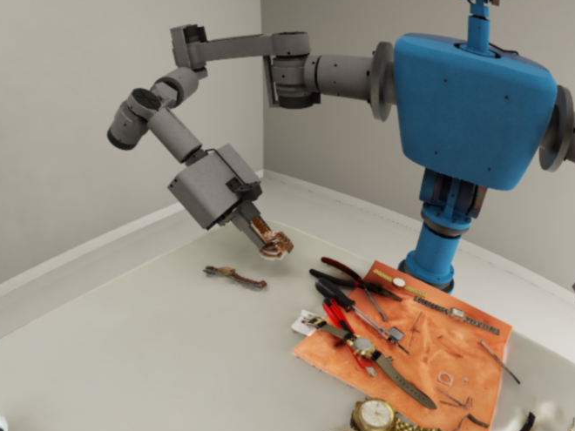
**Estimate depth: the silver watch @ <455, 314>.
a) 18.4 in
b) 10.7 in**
a) 18.4 in

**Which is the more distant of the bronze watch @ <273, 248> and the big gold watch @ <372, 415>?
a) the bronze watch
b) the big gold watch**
a) the bronze watch

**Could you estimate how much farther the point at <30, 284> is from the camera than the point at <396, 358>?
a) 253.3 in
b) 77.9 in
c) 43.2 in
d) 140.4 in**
c) 43.2 in

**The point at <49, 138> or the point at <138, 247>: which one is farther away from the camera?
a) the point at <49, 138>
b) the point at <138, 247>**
b) the point at <138, 247>

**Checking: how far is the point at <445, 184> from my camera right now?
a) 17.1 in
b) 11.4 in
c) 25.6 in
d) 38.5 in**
c) 25.6 in

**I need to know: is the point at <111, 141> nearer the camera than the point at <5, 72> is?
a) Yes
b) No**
a) Yes

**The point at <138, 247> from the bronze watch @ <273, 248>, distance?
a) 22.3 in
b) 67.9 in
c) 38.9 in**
b) 67.9 in

